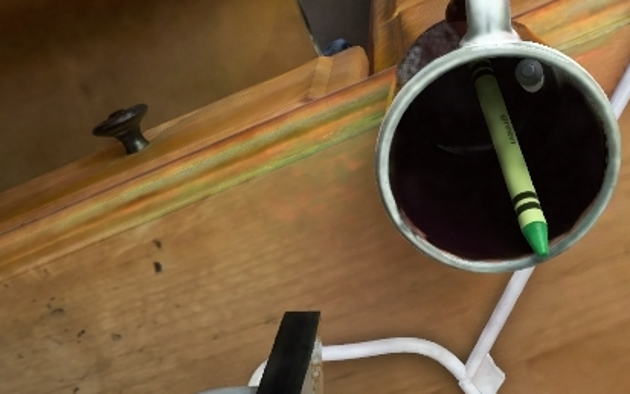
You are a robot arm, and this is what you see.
Q: Give me the depth of the spot at column 345, row 78.
1: 406 mm 2: 249 mm 3: 153 mm 4: 94 mm
A: 1
Q: Give me the depth of the green crayon seen at column 499, row 119.
1: 493 mm 2: 875 mm 3: 1552 mm 4: 278 mm
A: 4
Q: Give me the depth of the spot at column 359, row 132.
1: 332 mm 2: 234 mm
A: 1
Q: Give me the depth of the spot at column 415, row 322.
1: 224 mm 2: 366 mm
A: 2
Q: Give me the depth of the spot at column 46, row 385.
1: 852 mm 2: 1840 mm 3: 3972 mm 4: 395 mm
A: 4
Q: Give me the depth of the spot at column 308, row 283.
1: 697 mm 2: 362 mm 3: 1341 mm 4: 188 mm
A: 2
Q: How far from the camera would you say the spot at column 311, row 63 is?
1: 78 mm 2: 139 mm 3: 443 mm 4: 249 mm
A: 3
Q: What distance is the spot at column 617, row 90 from the camera at?
1: 187 mm 2: 515 mm 3: 311 mm 4: 853 mm
A: 3
